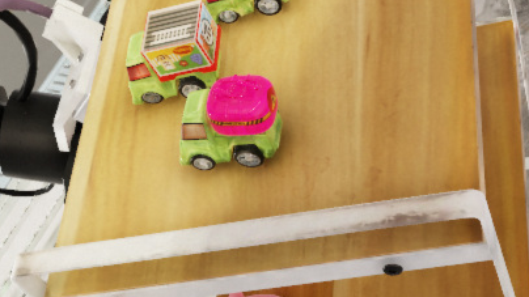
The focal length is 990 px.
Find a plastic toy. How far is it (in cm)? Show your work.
Pixel: (161, 63)
Edge pixels: (125, 62), (219, 43)
Span in pixels = √((219 - 125)² + (62 - 43)²) = 96 px
Real span ≈ 4.5 cm
Depth = focal length × real span / span in pixels = 990 × 4.5 / 96 = 46.4 cm
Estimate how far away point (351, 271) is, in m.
0.406
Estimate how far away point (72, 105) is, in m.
0.553
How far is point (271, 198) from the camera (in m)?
0.433
